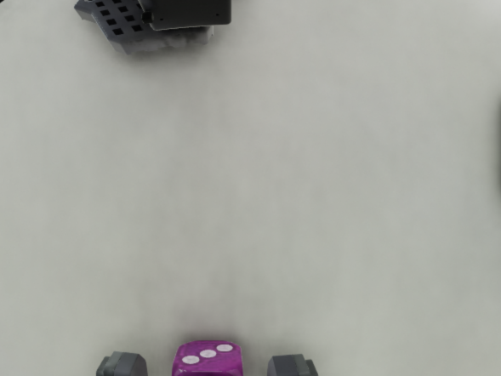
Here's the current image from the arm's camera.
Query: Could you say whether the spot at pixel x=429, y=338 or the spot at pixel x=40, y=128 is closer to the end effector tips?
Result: the spot at pixel x=429, y=338
